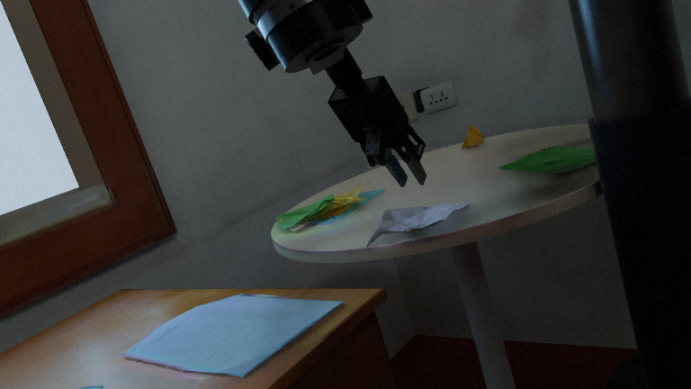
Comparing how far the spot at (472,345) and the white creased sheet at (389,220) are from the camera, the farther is the spot at (472,345).
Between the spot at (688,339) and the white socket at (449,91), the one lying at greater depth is the white socket at (449,91).
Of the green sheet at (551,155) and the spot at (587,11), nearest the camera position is the spot at (587,11).
